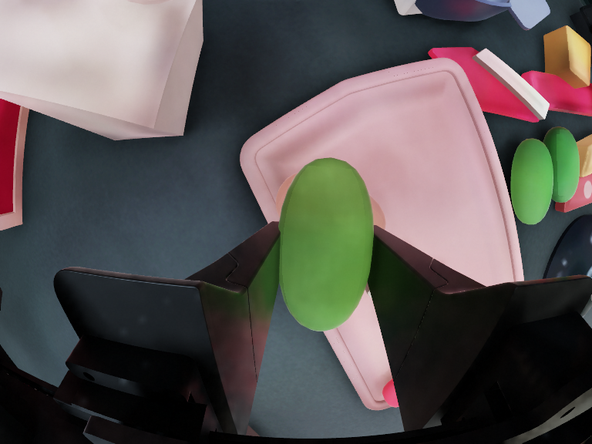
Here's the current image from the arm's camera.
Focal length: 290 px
1. Estimate depth: the green ellipsoid at (328,267). Answer in a sentence.
As far as I can tell, the green ellipsoid at (328,267) is 88 millimeters from the camera.
2. Would you say the point at (297,159) sits under 92 millimeters away from the camera?
no
3. From this vantage point, how far off is the point at (424,264)? Answer in a sentence.
The range from the camera to the point at (424,264) is 71 millimeters.
4. What distance separates the point at (480,169) from the camera? Answer in a sentence.
The z-distance from the camera to the point at (480,169) is 159 millimeters.
5. Which is farther out, the point at (48,385) or the point at (261,263)? Answer in a sentence.
From the camera's viewpoint, the farther of the point at (48,385) and the point at (261,263) is the point at (261,263).
6. Depth of the point at (591,98) from the viewer? Answer in a sentence.
The image puts the point at (591,98) at a depth of 141 millimeters.
7. What distance separates the point at (504,338) from the camera? Answer in a sentence.
Relative to the camera, the point at (504,338) sits at a depth of 39 millimeters.
